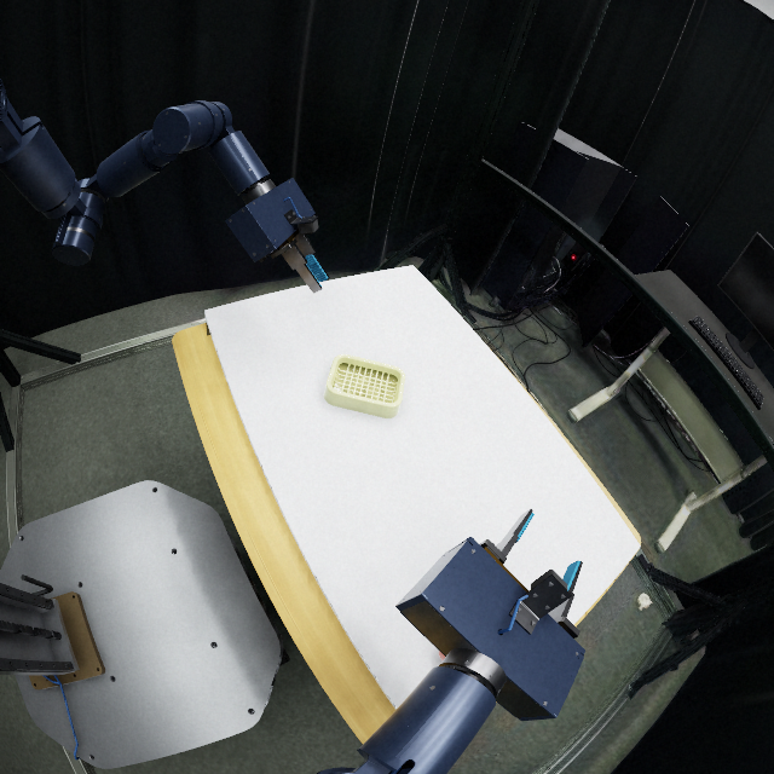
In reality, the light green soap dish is 4.8 inches wide.
